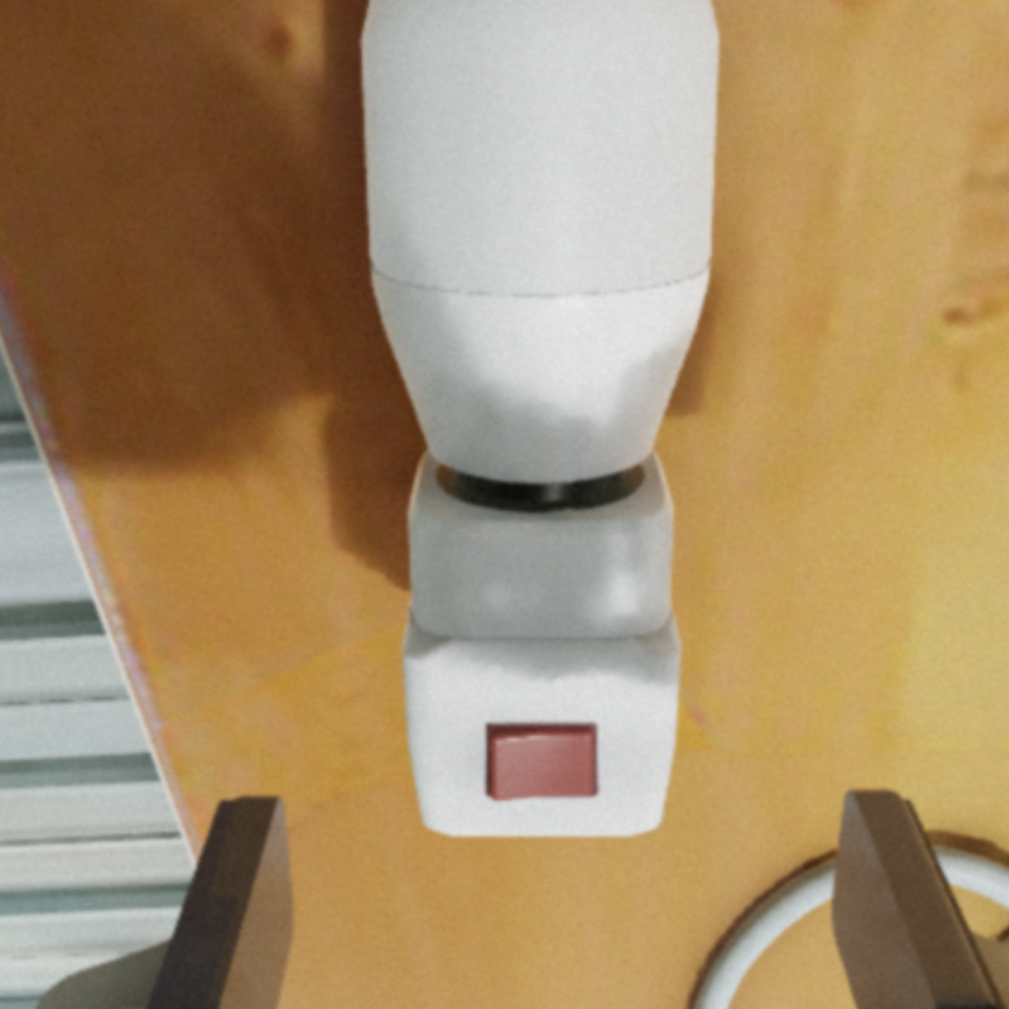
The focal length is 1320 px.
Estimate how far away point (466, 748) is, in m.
0.19
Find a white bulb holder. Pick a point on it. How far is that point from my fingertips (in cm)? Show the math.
Where the fingertips would meet: at (561, 822), depth ≈ 16.9 cm
White bulb holder: at (490, 732), depth ≈ 19.2 cm
Forward = object depth - fingertip depth = 19.2 - 16.9 = 2.3 cm
Right of the fingertips ≈ -1.0 cm
Down from the fingertips ≈ -0.8 cm
Straight-line distance = √(forward² + right² + down²) = √(2.3² + (-1.0)² + (-0.8)²) = 2.6 cm
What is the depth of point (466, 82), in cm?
15.8
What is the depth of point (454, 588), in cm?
18.6
